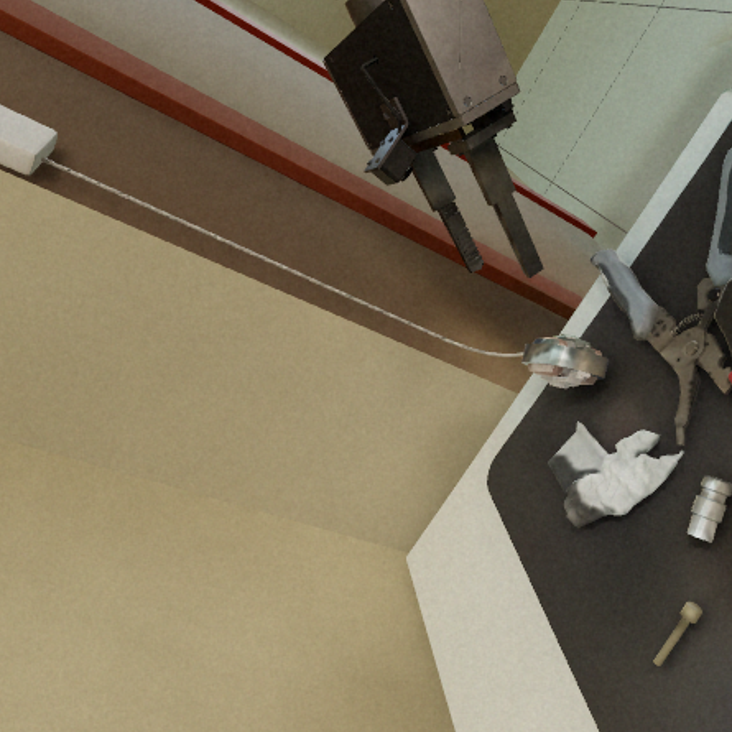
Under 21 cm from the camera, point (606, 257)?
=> nope
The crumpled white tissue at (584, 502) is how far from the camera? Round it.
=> approx. 45 cm
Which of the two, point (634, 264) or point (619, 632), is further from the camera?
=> point (634, 264)
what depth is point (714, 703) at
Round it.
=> approx. 33 cm
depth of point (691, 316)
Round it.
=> approx. 43 cm
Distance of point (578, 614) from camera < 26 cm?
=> nope
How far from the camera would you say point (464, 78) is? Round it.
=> approx. 38 cm
